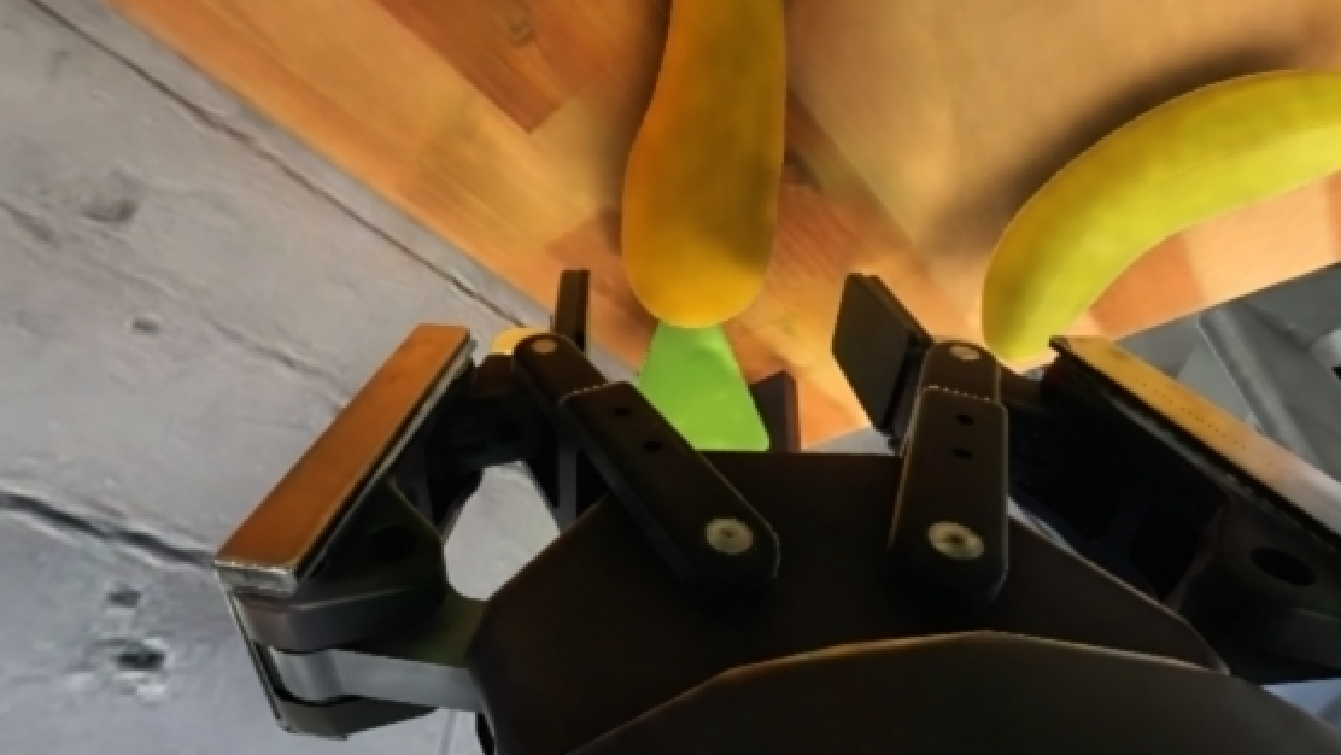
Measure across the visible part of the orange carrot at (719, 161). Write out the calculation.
Physical size: about 3.7 cm
Edges: (629, 157), (781, 164)
Size in pixels = sqrt((781 - 629)^2 + (164 - 157)^2) = 152 px
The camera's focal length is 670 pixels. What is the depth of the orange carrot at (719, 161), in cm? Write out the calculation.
Depth = focal length * physical size / size in pixels = 670 * 3.7 / 152 = 16.3 cm
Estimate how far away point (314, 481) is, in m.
0.08
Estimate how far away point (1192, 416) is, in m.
0.10
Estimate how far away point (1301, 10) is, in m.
0.15
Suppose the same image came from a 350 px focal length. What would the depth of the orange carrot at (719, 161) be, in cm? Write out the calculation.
Depth = focal length * physical size / size in pixels = 350 * 3.7 / 152 = 8.5 cm
